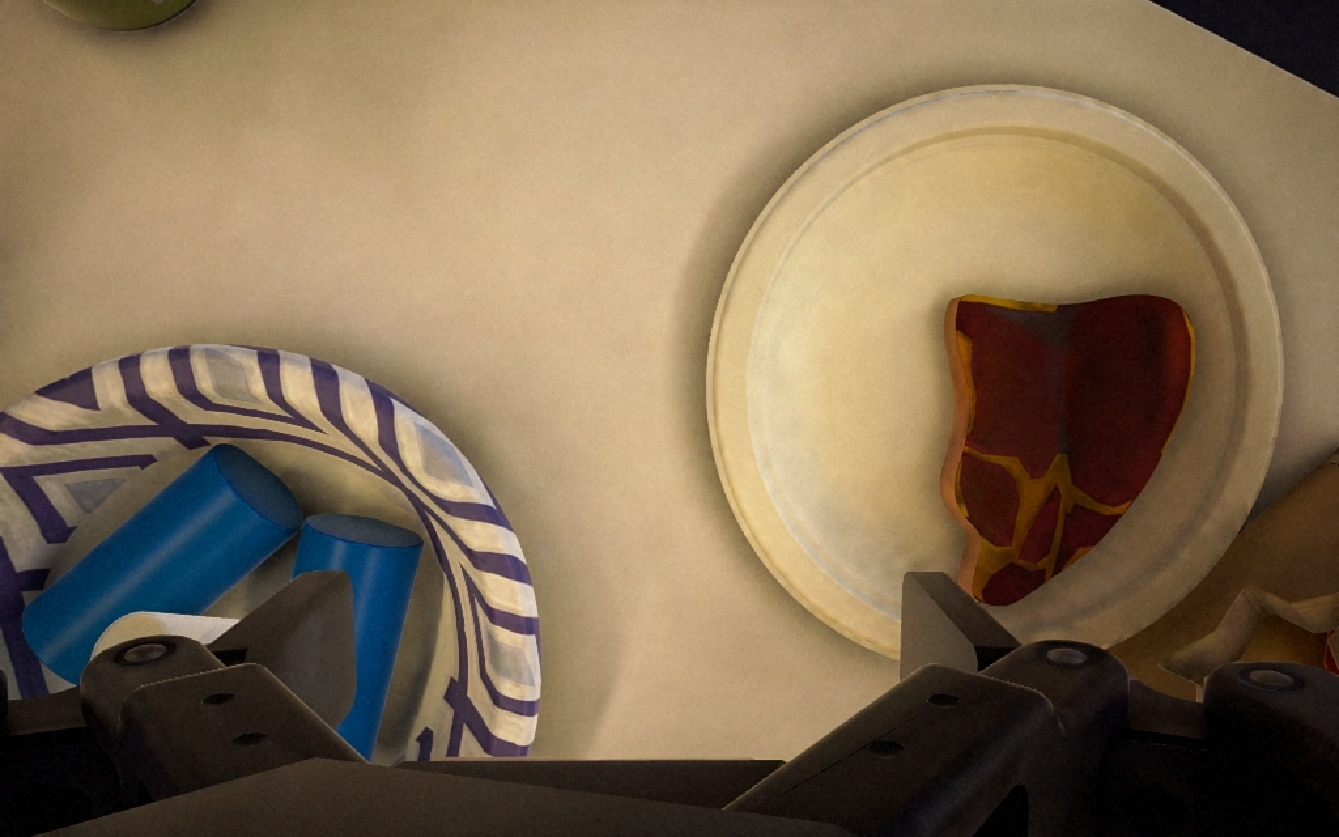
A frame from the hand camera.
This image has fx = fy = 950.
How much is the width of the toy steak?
For the toy steak, the width is 57 mm.
